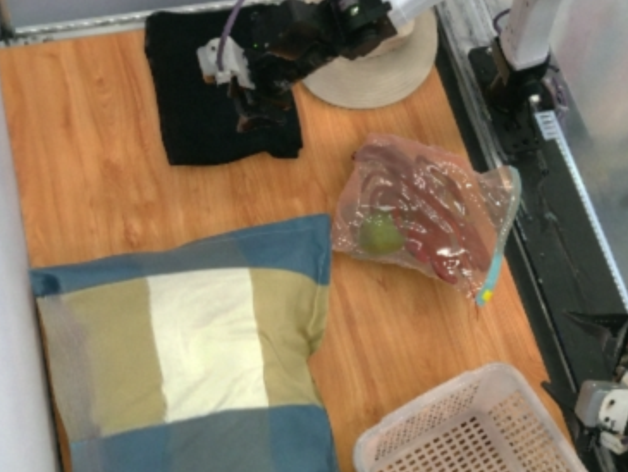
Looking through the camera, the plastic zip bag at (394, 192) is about 1.32 meters away.
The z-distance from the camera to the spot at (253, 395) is 1.13 meters.
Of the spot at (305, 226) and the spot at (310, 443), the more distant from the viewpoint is the spot at (305, 226).
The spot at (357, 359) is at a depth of 1.32 meters.
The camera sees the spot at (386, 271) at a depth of 1.38 meters.
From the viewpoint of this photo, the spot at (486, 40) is 1.58 meters away.
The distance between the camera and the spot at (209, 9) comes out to 1.58 meters.
